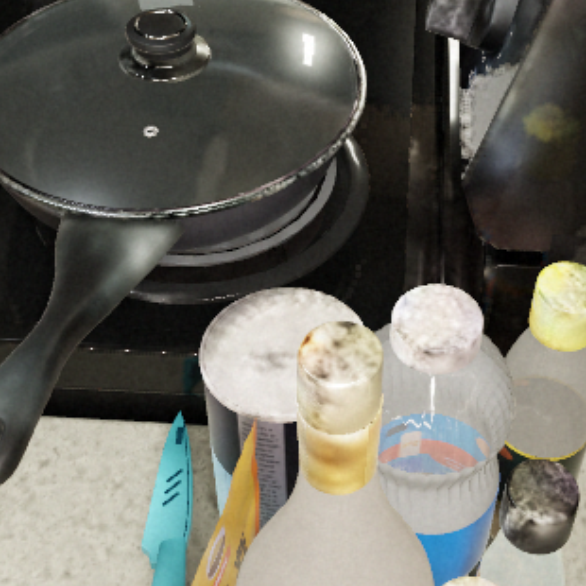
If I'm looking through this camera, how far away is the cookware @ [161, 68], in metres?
0.692

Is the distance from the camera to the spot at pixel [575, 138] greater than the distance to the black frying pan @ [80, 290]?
no

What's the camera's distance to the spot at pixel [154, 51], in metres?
0.681

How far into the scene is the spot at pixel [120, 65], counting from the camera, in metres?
0.702

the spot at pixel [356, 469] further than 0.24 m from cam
yes

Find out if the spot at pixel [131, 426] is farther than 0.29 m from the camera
yes

